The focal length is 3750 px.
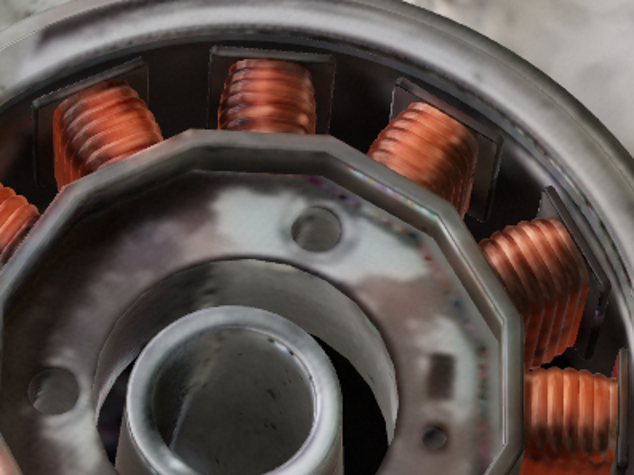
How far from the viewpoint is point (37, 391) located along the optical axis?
45.7 cm

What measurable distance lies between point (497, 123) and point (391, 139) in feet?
0.047

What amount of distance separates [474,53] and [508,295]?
3.6 cm

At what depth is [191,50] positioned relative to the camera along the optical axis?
1.559 feet

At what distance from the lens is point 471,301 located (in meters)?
0.460

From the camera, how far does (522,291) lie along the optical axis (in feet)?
1.500

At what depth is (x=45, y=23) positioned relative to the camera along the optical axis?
47.3cm

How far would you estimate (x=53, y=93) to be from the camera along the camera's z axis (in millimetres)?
468

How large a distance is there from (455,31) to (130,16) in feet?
0.135

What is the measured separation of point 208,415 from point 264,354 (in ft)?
0.063

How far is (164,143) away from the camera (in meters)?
0.461

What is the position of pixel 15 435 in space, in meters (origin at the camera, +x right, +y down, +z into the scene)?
(-0.036, 0.024, 0.449)

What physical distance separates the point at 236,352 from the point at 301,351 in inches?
0.42

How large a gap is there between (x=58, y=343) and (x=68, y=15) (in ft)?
0.147

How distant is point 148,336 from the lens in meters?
0.470

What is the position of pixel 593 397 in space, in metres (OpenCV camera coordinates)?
(0.033, 0.019, 0.451)

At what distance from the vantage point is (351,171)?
46.2 cm

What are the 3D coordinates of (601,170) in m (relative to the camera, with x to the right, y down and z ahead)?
(0.035, -0.008, 0.465)
